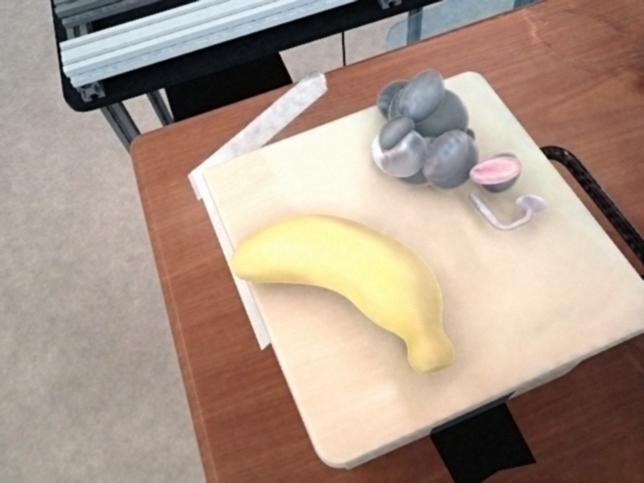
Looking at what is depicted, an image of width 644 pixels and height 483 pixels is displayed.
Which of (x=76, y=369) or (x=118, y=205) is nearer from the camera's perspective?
(x=76, y=369)

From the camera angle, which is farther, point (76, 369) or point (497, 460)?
point (76, 369)

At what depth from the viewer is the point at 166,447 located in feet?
3.082

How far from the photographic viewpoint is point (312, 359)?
21.1 centimetres

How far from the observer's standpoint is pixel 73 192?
1.230m

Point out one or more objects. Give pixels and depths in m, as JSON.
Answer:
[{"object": "grey toy", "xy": [425, 153], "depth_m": 0.220}, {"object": "yellow banana toy", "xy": [310, 247], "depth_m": 0.204}]

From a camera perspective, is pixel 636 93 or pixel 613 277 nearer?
pixel 613 277

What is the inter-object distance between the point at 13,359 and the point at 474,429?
1030 mm

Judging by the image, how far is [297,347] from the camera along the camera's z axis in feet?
0.701

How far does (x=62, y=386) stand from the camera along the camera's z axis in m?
1.010

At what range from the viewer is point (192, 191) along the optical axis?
38.2cm

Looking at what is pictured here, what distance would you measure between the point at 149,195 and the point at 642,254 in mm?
313

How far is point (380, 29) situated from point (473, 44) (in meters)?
1.050

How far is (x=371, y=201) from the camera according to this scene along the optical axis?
0.799 feet

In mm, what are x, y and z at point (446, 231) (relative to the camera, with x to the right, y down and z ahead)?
(54, -4, 233)

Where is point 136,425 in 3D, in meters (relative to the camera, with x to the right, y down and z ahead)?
(-0.335, 0.331, 0.963)

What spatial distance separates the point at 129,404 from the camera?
3.223 ft

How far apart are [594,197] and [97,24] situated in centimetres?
48.2
